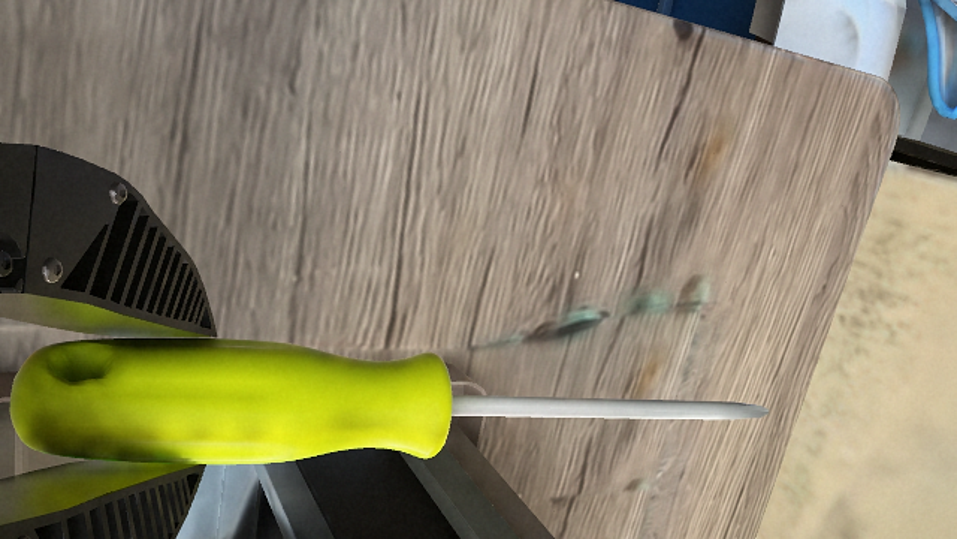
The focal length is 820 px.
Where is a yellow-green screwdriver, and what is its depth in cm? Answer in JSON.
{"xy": [247, 393], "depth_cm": 16.7}
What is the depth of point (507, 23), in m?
0.329
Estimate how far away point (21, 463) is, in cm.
24.2
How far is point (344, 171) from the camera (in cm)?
31.9
